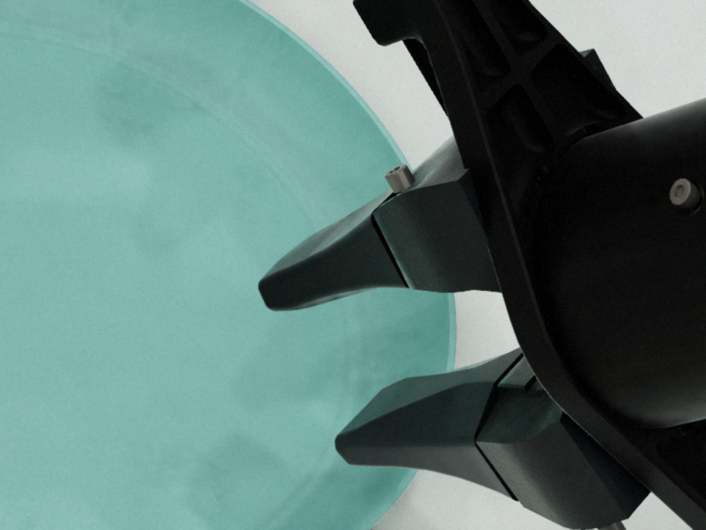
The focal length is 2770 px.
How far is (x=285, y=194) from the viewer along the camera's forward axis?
70.8 cm

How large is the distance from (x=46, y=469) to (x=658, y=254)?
0.662 ft

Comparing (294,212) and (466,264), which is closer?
(466,264)

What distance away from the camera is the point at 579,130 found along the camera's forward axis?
52.0 cm

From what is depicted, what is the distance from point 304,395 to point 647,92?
16.5 cm

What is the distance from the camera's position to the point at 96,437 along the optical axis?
0.645 meters

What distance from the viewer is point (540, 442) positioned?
1.709 feet

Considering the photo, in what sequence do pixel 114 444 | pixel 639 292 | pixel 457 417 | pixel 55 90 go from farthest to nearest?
pixel 55 90 > pixel 114 444 > pixel 457 417 > pixel 639 292

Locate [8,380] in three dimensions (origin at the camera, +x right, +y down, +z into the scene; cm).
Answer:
(-8.0, 2.7, 64.6)

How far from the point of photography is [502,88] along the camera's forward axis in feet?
1.667

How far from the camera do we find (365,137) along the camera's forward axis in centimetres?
70.6

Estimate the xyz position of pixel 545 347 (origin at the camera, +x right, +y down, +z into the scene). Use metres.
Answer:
(0.035, 0.015, 0.503)

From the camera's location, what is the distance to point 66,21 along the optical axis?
28.08 inches

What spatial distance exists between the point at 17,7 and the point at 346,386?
131mm

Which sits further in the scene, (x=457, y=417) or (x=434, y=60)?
(x=457, y=417)

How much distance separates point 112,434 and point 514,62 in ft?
0.582

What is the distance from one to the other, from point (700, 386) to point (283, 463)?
18.4 centimetres

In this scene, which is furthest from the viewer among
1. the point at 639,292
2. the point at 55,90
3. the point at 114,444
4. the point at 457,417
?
the point at 55,90

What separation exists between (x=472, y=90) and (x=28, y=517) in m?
0.179

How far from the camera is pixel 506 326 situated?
28.09 inches

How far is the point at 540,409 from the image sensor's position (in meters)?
0.529

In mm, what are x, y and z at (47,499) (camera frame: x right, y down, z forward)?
(-69, 53, 630)
